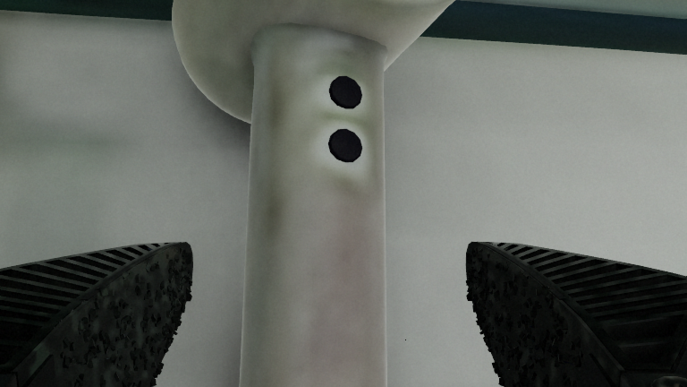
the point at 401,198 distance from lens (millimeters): 294
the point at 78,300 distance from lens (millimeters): 107
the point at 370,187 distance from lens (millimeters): 214
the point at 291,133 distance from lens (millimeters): 214
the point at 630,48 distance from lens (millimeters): 368
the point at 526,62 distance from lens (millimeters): 349
